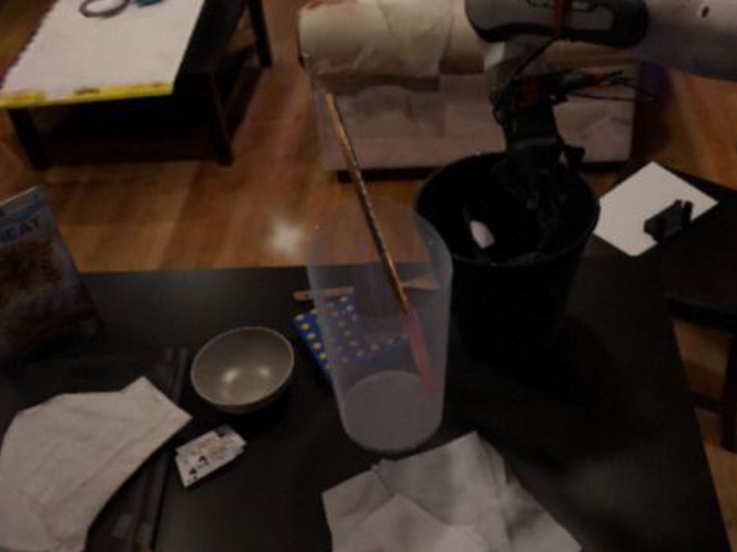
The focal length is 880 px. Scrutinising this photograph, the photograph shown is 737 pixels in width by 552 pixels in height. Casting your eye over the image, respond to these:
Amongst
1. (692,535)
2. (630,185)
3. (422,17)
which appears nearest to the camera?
(692,535)

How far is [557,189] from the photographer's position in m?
1.193

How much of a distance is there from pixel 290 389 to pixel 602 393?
499mm

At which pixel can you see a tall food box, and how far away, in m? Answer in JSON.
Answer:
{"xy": [51, 312], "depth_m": 1.522}

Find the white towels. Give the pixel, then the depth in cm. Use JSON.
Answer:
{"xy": [447, 493], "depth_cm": 125.6}

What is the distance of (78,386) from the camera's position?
1.461m

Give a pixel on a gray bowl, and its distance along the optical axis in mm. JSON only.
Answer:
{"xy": [235, 376], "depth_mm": 1468}

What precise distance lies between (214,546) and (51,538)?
0.219 meters

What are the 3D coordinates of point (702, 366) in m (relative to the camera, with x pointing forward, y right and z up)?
(2.339, 0.895, -0.243)

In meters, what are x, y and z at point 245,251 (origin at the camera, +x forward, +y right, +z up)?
(2.898, -0.404, 0.080)

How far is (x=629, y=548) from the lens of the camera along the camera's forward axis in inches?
46.30

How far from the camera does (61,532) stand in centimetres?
122.8

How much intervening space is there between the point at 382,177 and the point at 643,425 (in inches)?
74.82

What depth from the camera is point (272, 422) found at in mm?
1399

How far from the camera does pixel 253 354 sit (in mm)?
1484

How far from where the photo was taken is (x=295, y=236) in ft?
9.610

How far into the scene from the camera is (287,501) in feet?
4.230

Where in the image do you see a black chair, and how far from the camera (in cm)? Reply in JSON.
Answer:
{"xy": [734, 273], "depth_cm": 195.1}

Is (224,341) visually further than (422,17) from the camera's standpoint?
No

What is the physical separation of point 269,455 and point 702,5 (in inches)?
34.46
